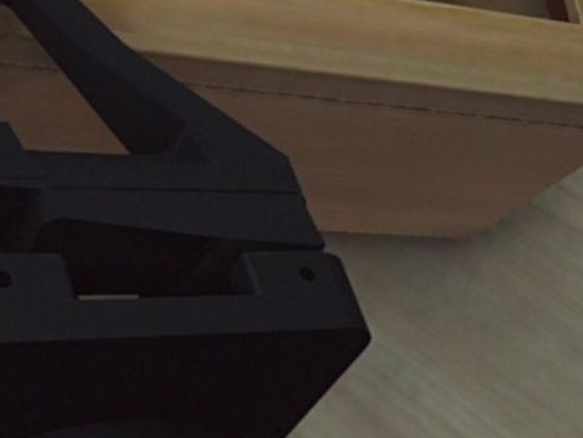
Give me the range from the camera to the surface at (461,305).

39.2 cm.

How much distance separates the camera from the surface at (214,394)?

18.9 cm.

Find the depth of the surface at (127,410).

18.4 cm.

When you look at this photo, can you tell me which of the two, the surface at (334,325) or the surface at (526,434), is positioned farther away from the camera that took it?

The surface at (526,434).

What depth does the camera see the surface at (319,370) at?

19.3 cm.

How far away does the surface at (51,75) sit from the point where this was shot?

26.8 cm.

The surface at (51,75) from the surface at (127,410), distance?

10.4 cm.

